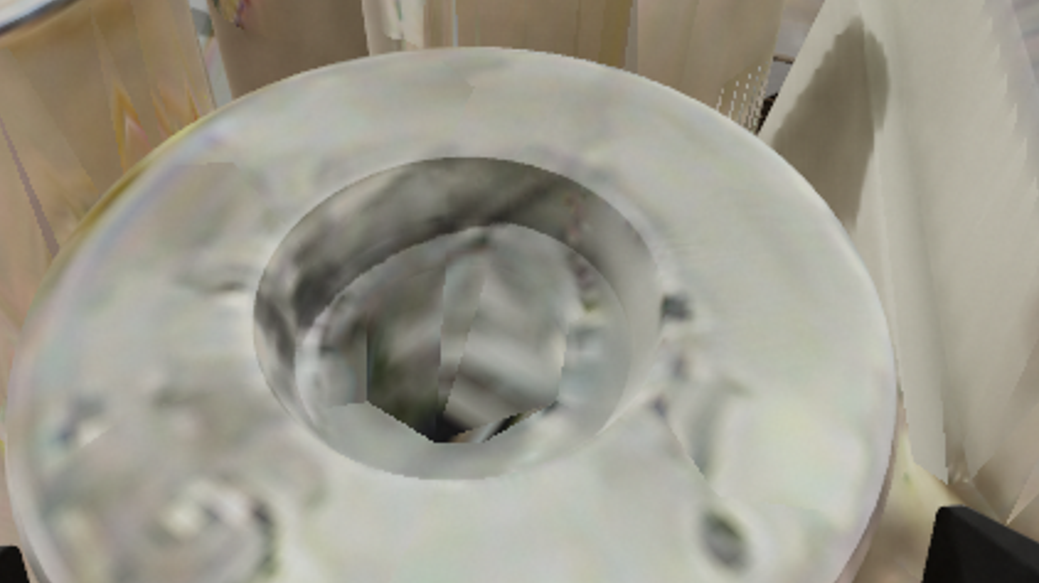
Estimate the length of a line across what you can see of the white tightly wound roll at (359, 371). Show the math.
Actual size: about 8.7 cm
Opposite edges: (9, 371), (895, 371)
Size in the image = 895 - 9 = 886 px
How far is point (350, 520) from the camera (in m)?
0.082
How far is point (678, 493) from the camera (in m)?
0.084
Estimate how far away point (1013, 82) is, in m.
0.145
